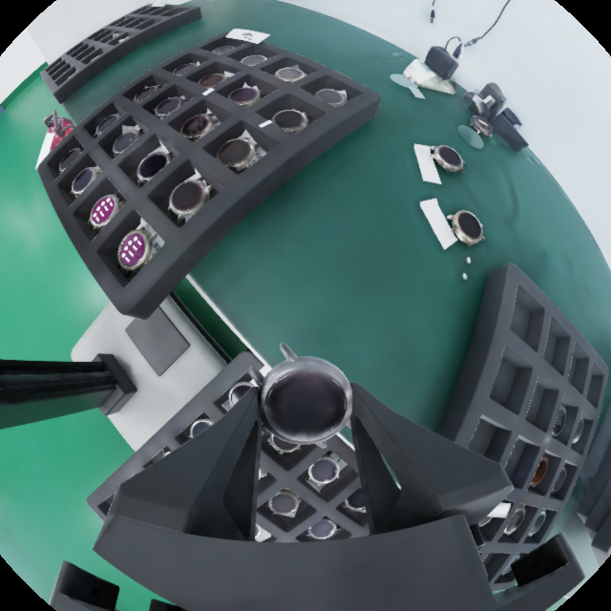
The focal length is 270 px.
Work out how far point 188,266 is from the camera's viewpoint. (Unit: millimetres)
Approximately 228 millimetres
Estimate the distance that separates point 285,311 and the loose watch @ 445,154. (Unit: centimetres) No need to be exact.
Approximately 28 centimetres
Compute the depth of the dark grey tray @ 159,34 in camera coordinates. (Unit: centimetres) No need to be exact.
Approximately 31 centimetres
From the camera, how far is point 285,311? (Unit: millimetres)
Approximately 238 millimetres
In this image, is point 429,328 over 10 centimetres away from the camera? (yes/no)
Yes
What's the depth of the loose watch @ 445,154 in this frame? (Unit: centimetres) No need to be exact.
Approximately 27 centimetres
